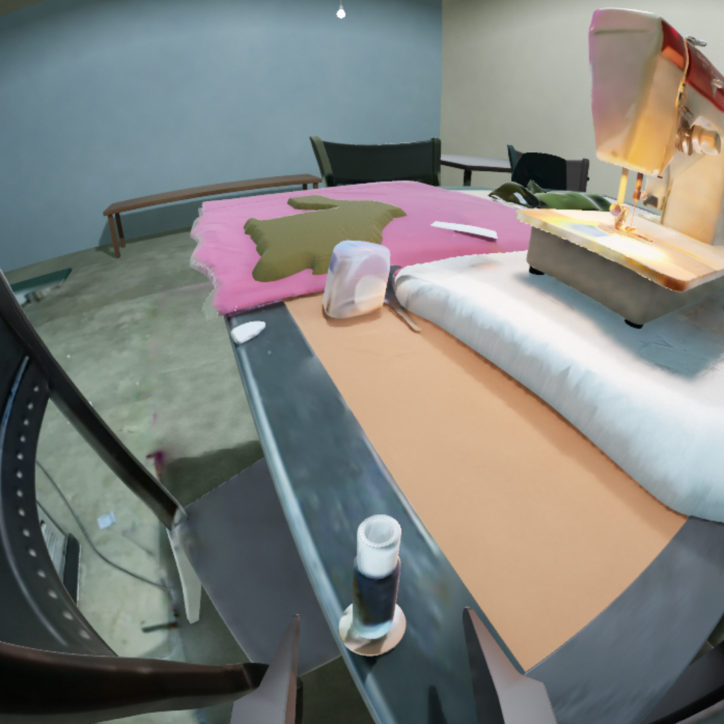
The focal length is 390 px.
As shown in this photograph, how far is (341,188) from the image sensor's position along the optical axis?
85.9 cm

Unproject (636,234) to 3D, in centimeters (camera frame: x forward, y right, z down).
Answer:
(28.2, 25.4, -11.2)

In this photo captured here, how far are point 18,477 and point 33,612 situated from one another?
0.525 feet

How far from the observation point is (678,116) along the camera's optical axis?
20.7 centimetres

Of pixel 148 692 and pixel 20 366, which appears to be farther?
pixel 20 366

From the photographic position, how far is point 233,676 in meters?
0.21

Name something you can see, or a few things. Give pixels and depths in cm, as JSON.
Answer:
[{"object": "thread spool", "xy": [359, 625], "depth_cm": 11.3}, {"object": "green fabric garment", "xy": [334, 224], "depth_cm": 52.5}, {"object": "translucent plastic case", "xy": [361, 291], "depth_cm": 32.2}]

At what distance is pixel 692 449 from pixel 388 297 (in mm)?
276

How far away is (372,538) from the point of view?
0.10 metres

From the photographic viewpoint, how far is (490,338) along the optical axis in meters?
0.28

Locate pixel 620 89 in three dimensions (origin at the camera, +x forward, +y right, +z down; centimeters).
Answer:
(20.4, 20.9, -21.0)

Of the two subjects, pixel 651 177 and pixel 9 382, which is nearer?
pixel 9 382

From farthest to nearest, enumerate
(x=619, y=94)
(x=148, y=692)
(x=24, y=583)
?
(x=619, y=94) → (x=24, y=583) → (x=148, y=692)

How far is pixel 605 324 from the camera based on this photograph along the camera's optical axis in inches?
10.40

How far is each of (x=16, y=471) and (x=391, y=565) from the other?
0.32 m

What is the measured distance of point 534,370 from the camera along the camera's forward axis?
24.5 cm

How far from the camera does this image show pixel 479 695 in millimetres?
75

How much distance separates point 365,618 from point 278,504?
0.48 meters
